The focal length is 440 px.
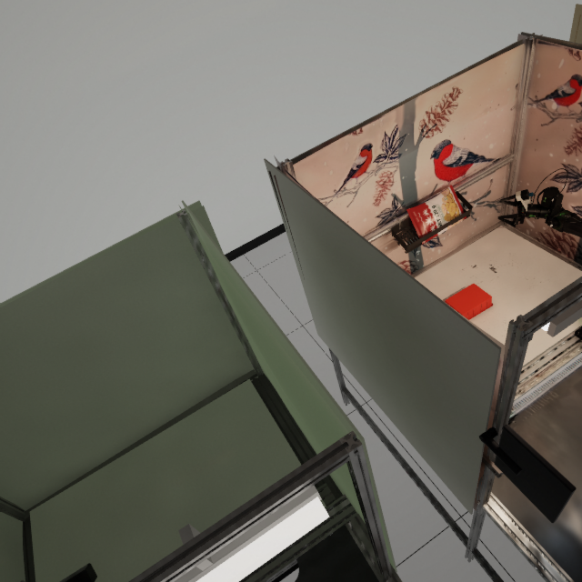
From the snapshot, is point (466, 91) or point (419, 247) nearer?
point (466, 91)

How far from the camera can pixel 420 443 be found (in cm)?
172.4

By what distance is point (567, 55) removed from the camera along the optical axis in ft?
5.78

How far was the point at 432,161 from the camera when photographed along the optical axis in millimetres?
2038

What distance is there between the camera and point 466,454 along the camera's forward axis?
1.37 meters

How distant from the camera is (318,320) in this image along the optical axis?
2178 mm

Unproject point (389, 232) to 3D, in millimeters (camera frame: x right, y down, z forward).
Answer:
(479, -285, 2156)

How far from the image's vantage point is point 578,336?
1904 millimetres

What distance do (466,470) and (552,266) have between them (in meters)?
1.27

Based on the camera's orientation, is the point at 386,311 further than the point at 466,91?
No

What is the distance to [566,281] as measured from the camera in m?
2.13

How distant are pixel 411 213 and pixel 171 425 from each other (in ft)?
4.91

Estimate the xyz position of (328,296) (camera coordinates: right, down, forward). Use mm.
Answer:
(154, 24, 1816)

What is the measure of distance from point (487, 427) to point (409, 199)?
3.971 feet

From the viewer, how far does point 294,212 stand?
1652mm

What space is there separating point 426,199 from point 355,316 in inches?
32.40
